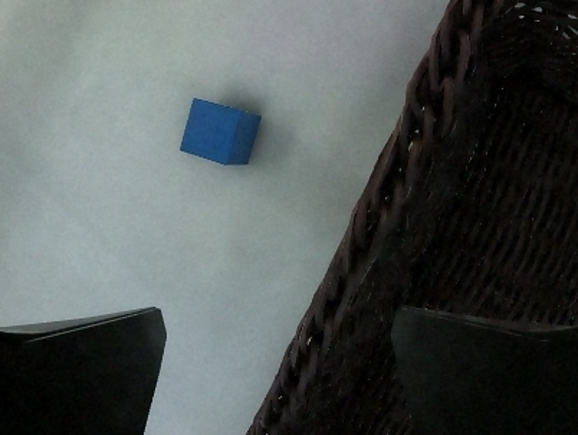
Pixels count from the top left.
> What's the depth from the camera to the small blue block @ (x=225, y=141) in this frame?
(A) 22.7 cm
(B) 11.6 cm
A
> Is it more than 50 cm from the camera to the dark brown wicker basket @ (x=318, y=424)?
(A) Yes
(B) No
B
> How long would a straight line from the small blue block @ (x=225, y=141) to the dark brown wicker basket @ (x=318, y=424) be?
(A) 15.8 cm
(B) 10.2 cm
A
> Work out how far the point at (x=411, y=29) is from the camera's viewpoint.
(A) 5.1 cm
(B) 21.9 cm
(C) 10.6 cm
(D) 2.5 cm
B
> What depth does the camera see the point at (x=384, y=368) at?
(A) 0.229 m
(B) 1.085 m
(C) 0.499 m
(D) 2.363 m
A
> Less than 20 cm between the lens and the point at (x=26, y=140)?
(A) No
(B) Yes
A
